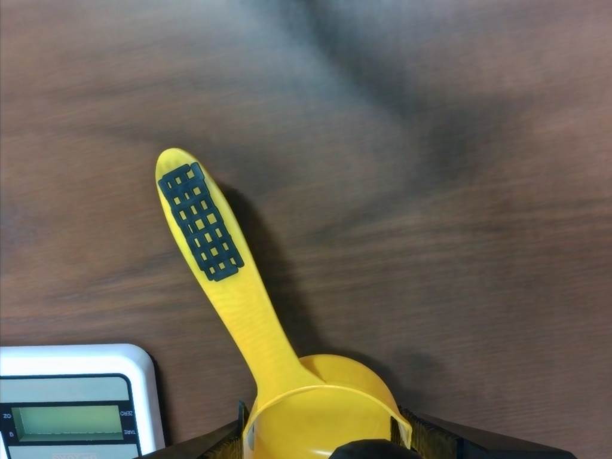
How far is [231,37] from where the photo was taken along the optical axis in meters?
0.14

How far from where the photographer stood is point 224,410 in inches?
7.71

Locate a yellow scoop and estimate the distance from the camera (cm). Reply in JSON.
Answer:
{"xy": [331, 390], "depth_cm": 15.9}

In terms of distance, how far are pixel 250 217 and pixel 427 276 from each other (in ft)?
0.28

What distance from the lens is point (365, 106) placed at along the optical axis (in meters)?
0.14

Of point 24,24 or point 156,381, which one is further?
point 156,381

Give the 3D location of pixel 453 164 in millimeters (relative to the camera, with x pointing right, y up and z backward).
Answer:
(62, 27, -151)

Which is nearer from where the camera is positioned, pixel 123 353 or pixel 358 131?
pixel 358 131

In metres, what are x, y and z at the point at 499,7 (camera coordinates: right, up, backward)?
(0.071, 0.082, -0.132)

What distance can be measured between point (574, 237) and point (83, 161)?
0.22 metres

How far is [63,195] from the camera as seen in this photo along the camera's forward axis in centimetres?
15.7

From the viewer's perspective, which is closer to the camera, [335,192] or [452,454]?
[452,454]

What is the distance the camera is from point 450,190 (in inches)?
6.10

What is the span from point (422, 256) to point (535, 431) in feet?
0.42

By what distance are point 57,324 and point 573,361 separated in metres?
0.26

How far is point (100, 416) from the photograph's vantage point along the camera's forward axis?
179mm

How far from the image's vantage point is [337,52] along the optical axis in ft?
0.45

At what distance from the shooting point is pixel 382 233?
0.16 meters
